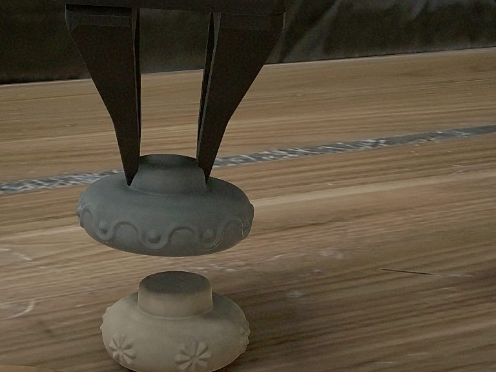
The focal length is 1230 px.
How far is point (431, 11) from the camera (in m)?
1.06
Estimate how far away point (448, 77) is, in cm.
95.5
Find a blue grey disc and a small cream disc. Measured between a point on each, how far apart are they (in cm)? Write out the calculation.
Blue grey disc: pixel (163, 197), depth: about 41.5 cm
Small cream disc: pixel (177, 308), depth: about 42.6 cm
Gap across the image: about 3.8 cm
Depth gap = 42.6 - 41.5 = 1.1 cm
Distance = sqrt(gap across the image^2 + depth gap^2) = sqrt(3.8^2 + 1.1^2) = 4.0 cm
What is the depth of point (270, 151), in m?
0.72
